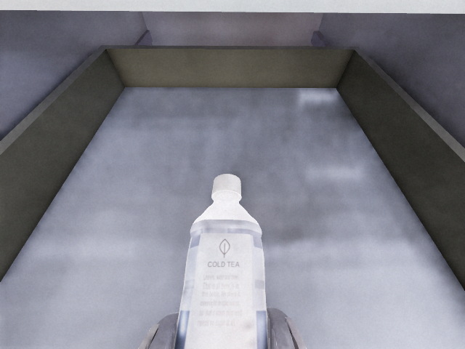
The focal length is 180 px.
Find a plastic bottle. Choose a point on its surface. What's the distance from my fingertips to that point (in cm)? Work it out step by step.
Where the fingertips would meet: at (223, 319), depth ≈ 13.6 cm
Plastic bottle: at (232, 259), depth ≈ 12.9 cm
Forward = object depth − fingertip depth = 12.9 − 13.6 = -0.7 cm
Right of the fingertips ≈ 0.7 cm
Down from the fingertips ≈ -5.0 cm
Distance = √(forward² + right² + down²) = √((-0.7)² + 0.7² + (-5.0)²) = 5.1 cm
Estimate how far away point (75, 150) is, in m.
0.282
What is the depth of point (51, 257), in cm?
20.4
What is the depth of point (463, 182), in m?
0.188
